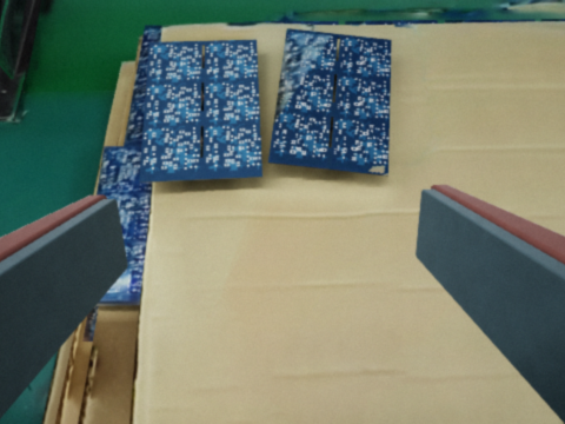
How much jaw opening does the circuit board panel at (227, 112) require? (in millimeters)
=> 95
Looking at this photo, what's the depth of the circuit board panel at (227, 112)? (in millimeters)
=> 304
